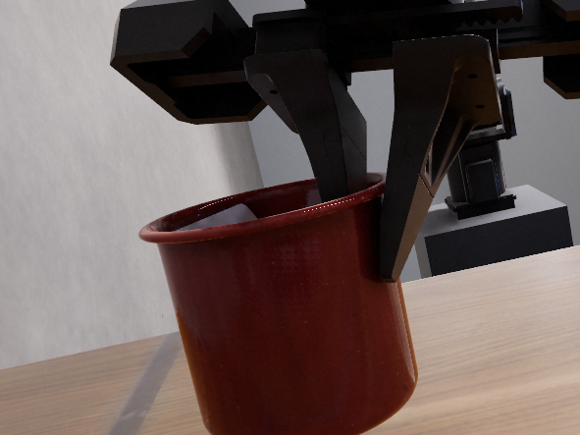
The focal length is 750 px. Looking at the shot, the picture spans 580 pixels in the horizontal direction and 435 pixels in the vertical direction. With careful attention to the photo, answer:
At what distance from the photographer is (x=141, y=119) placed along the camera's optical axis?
4.922 feet

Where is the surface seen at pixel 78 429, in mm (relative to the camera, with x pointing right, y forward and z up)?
(-124, 444, -125)

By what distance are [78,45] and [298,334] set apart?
1.095 metres

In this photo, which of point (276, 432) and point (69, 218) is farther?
point (69, 218)

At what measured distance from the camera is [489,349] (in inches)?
16.23

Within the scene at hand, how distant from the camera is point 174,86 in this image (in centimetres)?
29.6

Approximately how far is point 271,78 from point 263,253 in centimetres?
6.0

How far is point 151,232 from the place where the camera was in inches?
9.71

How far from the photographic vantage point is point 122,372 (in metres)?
0.526

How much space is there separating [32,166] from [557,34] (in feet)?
2.696

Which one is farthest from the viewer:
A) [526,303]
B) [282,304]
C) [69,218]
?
[69,218]

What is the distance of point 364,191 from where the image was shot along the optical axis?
0.771 feet

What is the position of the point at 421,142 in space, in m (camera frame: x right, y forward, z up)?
(0.042, 0.237, 0.024)

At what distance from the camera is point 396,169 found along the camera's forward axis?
23.9 cm

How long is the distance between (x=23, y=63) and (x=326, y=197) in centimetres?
85.4

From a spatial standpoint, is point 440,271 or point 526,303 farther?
point 440,271

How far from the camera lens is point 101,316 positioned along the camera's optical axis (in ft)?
3.484
